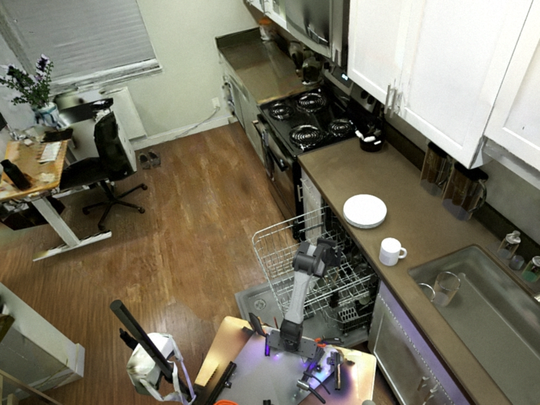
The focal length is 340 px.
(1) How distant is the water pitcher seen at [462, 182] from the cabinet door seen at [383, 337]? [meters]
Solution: 0.87 metres
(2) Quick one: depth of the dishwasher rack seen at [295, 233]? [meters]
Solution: 2.01 metres
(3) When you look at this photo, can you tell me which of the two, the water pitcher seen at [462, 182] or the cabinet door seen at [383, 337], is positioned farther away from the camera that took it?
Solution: The cabinet door
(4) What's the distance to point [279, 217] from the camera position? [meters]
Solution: 3.02 metres
